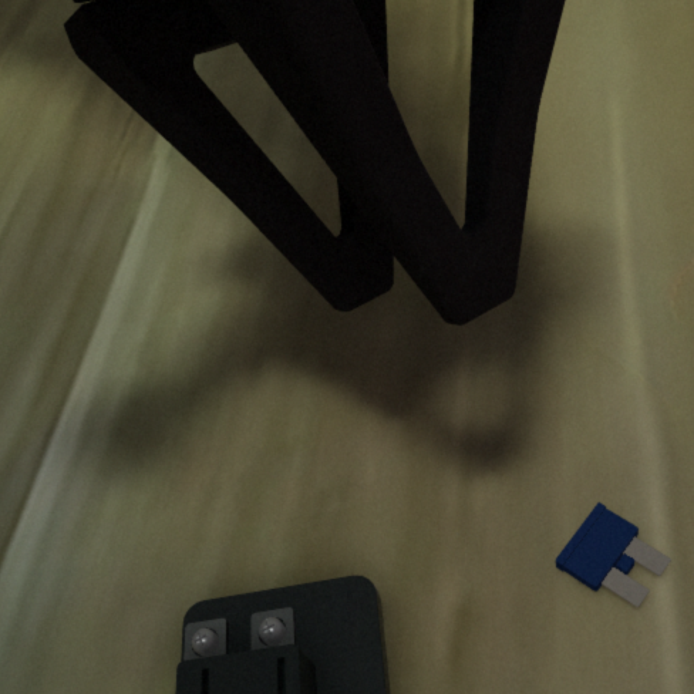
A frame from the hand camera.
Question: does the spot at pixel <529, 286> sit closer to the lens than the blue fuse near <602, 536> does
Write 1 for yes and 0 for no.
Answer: 0

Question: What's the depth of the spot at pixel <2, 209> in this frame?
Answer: Around 33.0 cm.

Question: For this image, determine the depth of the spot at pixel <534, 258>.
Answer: The depth is 24.8 cm.

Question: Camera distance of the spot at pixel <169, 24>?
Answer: The camera is 15.7 cm from the spot at pixel <169, 24>.

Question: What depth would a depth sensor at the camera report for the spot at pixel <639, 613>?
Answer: About 18.2 cm.

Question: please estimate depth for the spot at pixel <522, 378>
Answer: Looks like 22.4 cm.

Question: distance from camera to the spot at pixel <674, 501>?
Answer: 19.5 cm.

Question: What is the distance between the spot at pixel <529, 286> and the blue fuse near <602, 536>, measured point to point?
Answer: They're about 8.0 cm apart.

